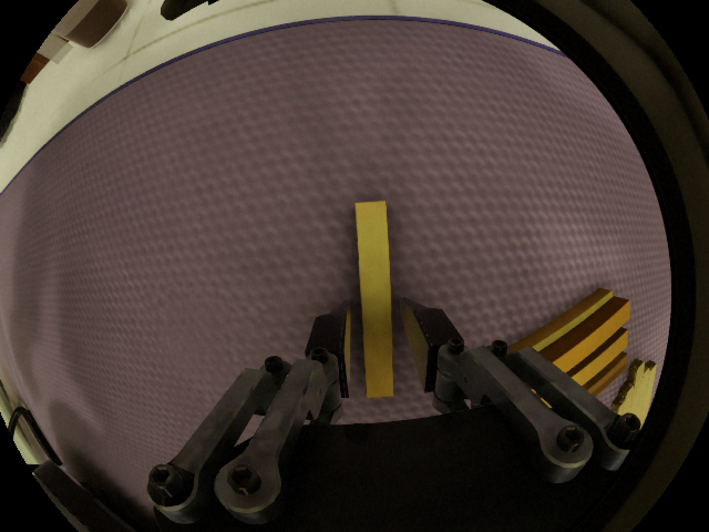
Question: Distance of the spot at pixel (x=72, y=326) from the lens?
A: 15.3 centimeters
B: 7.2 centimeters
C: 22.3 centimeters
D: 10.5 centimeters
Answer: A

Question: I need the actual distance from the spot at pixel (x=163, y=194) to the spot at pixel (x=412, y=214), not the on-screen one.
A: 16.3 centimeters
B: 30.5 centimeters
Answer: A

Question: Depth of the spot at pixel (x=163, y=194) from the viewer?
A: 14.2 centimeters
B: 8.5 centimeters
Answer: A

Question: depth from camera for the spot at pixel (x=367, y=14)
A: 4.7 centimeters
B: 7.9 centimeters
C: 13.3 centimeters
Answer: C

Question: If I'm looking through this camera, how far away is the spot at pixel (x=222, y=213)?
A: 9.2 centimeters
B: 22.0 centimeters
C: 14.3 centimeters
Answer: C

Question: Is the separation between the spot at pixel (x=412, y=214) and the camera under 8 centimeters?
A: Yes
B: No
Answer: B

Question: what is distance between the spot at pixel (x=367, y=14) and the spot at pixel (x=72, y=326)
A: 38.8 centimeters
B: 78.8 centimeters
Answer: A

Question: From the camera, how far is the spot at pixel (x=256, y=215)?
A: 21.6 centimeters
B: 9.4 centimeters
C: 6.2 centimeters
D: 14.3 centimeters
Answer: D

